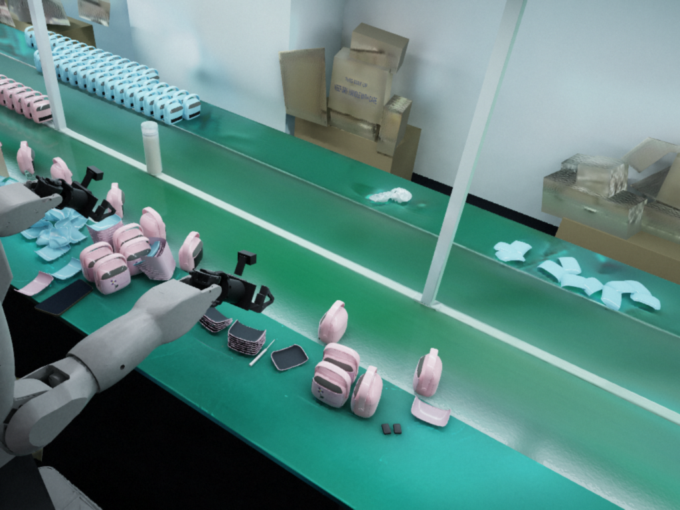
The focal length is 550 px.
Where along the depth axis is the spot at (447,356), counting from the camera in meters? Reply in plain English. The range from the camera to the spot at (447,356) is 1.76 m.
Which one's further back, the spot at (311,196) or the spot at (57,216)? Reply in plain English. Given the spot at (311,196) and the spot at (57,216), the farther one from the lens is the spot at (311,196).
What's the camera's distance to the spot at (210,155) in meters? Reply in plain English. Measured from the camera, the spot at (210,155) is 2.64 m away.
The spot at (210,155) and the light blue curved panel at pixel (613,295): distance in meters? Reply in plain English. Taking depth into account, the spot at (210,155) and the light blue curved panel at pixel (613,295) are 1.85 m apart.
Who is nearer to the camera, the spot at (261,236) or the spot at (276,305)? Reply in plain English. Between the spot at (261,236) and the spot at (276,305), the one more in the foreground is the spot at (276,305).
Need depth of the light blue curved panel at pixel (613,295) from the camera. [meters] Reply in plain English. Seen from the camera, the light blue curved panel at pixel (613,295) lies at a depth of 2.03 m.
Let me know the depth of the spot at (153,210). [meters] Reply in plain English. From the look of it, the spot at (153,210) is 2.01 m from the camera.
